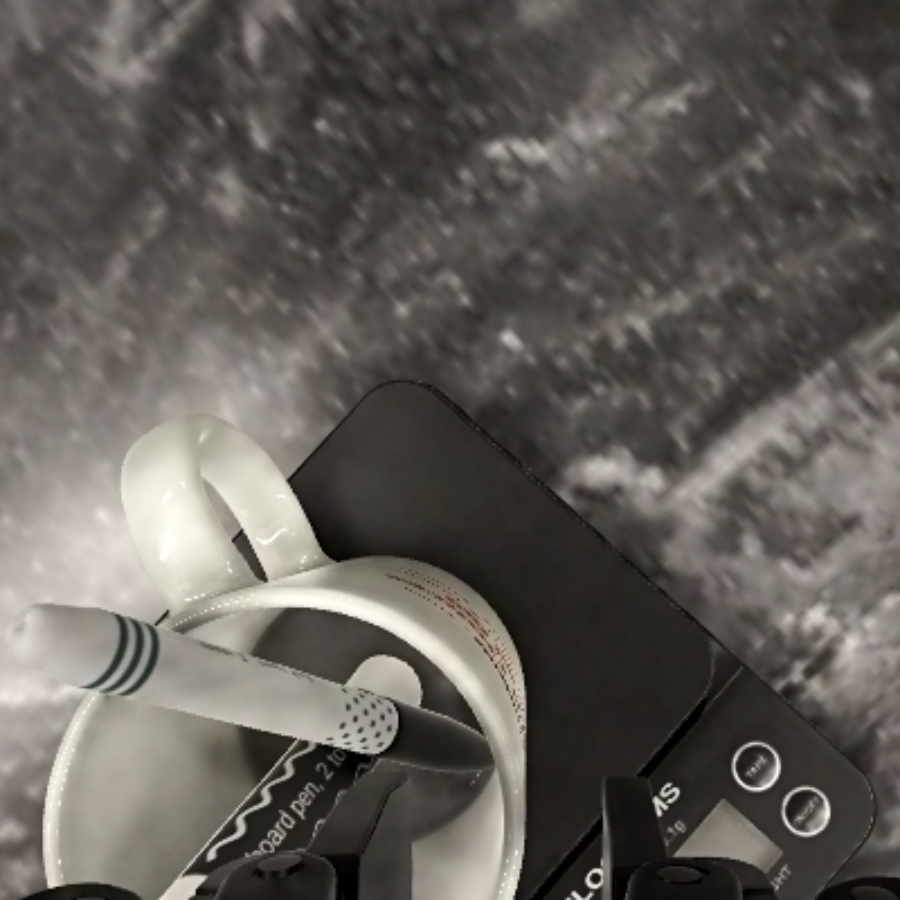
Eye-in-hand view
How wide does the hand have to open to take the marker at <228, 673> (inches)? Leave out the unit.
0.5
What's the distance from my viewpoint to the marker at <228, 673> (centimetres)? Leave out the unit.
15.3
